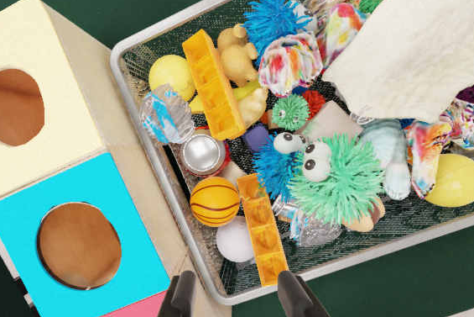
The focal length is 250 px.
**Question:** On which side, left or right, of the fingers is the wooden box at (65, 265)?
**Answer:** left

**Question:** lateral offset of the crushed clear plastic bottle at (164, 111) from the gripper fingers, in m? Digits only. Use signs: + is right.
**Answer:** -0.069

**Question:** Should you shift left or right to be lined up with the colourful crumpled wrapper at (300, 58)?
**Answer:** right

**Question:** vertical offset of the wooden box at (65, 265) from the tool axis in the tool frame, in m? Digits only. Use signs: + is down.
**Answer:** 0.042

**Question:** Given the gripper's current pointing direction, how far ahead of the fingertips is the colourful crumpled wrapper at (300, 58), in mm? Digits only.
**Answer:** 107

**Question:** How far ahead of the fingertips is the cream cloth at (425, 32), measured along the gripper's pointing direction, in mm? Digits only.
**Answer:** 89

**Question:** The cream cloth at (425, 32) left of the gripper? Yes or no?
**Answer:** No

